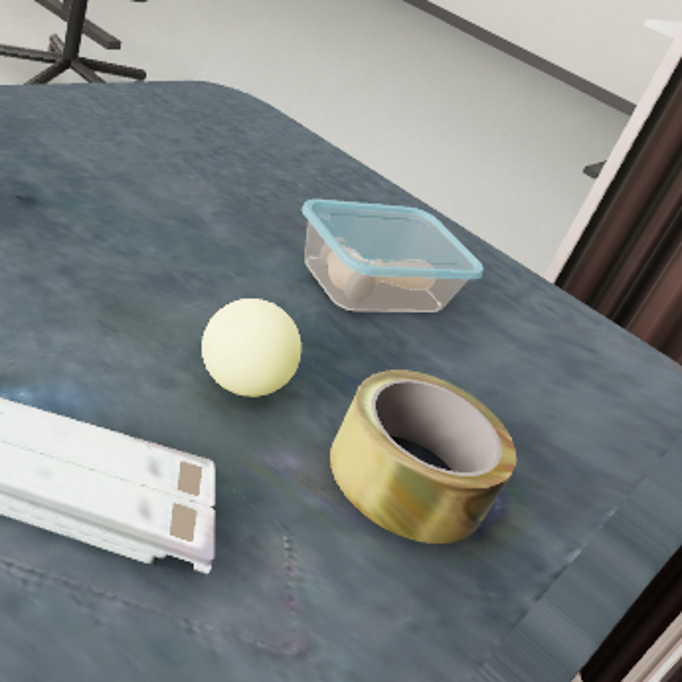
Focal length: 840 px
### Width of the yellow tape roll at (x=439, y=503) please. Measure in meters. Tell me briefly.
About 0.113m across.

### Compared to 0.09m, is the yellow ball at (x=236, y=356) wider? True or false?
false

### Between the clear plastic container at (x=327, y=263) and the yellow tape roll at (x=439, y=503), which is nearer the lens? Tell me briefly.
Going with the yellow tape roll.

